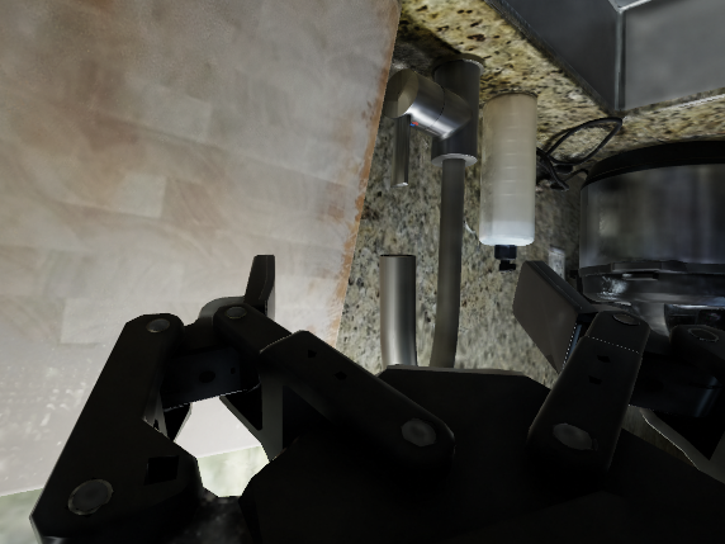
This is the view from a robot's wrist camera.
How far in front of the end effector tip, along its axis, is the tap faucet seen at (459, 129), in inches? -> About 12.3 in
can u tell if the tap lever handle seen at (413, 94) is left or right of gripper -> Right
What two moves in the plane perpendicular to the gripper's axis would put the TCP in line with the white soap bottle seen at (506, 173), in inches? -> Right: 6.8 in; down: 1.9 in
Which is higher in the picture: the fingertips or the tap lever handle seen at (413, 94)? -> The tap lever handle seen at (413, 94)
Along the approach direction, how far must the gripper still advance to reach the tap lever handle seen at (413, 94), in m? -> About 0.276 m
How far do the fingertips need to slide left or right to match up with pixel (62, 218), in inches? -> Left: 6.7 in
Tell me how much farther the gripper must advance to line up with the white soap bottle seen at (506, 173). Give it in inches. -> About 14.2 in
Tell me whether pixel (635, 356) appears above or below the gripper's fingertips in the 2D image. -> Below
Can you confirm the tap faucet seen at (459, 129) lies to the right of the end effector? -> Yes
